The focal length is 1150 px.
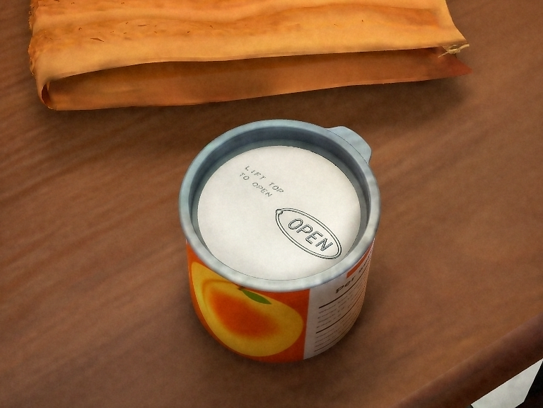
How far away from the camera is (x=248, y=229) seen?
14.81 inches

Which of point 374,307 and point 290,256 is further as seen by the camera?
point 374,307

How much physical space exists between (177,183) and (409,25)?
110 millimetres

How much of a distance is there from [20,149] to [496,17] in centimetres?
20.8

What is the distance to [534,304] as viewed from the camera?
41.9 centimetres

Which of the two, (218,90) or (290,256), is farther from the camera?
(218,90)

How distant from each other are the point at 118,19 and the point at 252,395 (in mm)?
156

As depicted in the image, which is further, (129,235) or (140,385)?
(129,235)

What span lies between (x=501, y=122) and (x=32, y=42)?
0.19 m

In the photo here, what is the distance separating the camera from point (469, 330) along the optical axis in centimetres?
41.3

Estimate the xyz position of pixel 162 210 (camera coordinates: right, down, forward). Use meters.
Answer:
(-0.041, 0.003, 0.440)

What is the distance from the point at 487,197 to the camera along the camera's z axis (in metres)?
0.44

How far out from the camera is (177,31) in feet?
1.44

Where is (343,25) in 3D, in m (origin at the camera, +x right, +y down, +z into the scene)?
(0.028, -0.069, 0.444)

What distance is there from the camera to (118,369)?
404 mm

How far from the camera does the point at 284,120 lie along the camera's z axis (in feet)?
1.28

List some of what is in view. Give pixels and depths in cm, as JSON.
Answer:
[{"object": "peach can", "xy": [273, 227], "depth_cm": 37.7}]

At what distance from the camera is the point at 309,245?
37.3cm
